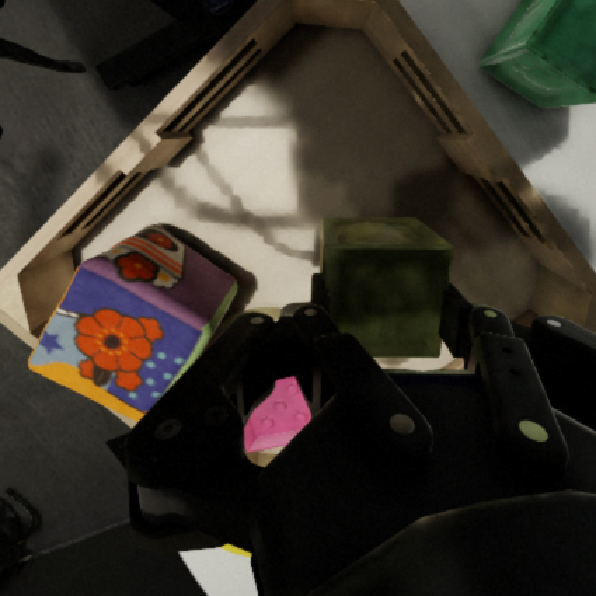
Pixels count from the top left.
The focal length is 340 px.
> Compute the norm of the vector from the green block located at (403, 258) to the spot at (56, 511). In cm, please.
191.9 cm
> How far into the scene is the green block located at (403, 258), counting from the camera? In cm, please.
14.1 cm
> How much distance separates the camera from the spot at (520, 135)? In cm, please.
20.1 cm
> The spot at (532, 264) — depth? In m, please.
0.240 m
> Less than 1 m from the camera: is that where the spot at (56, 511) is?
No
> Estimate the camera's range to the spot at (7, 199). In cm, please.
99.1 cm
